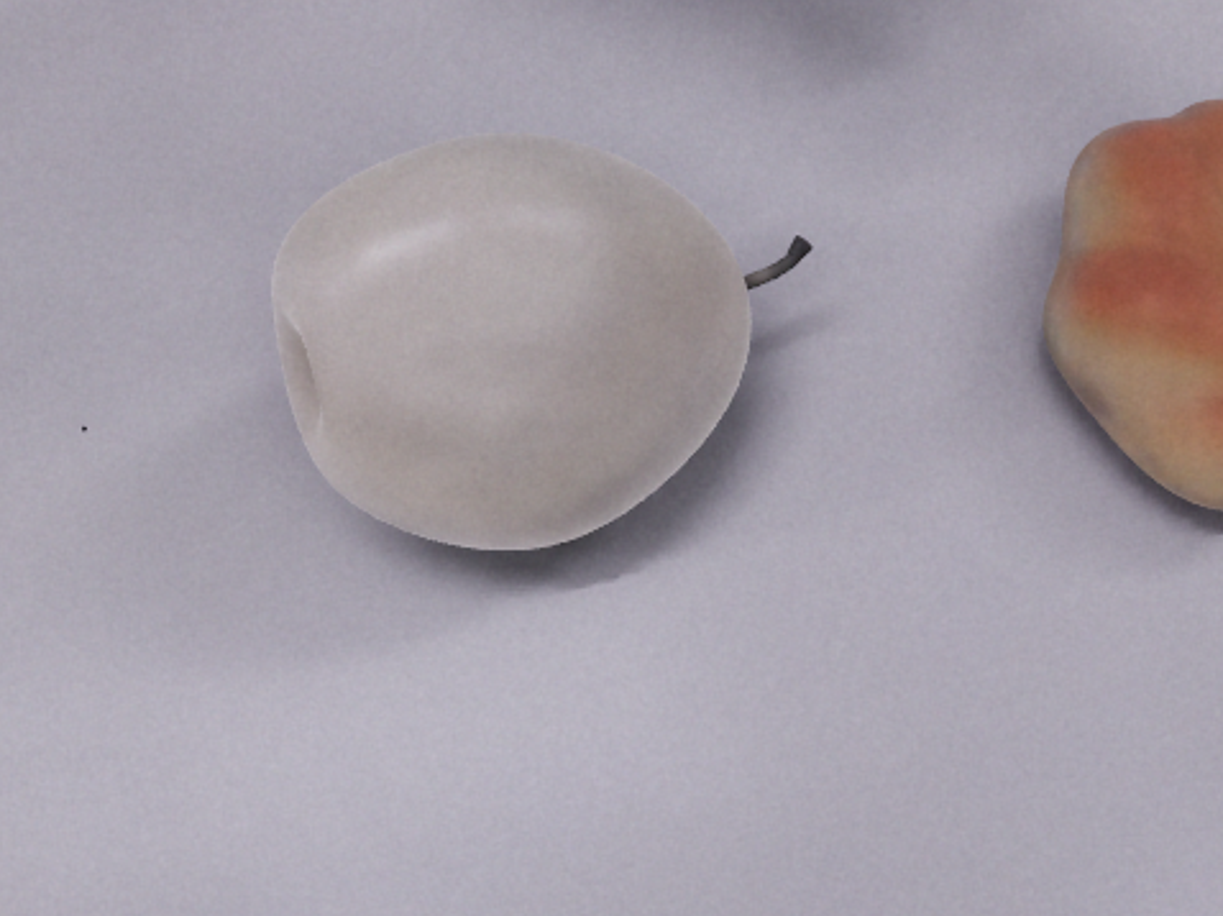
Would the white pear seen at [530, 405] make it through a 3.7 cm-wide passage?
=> Nope
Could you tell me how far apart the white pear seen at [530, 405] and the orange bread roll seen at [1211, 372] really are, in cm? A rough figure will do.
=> 14 cm
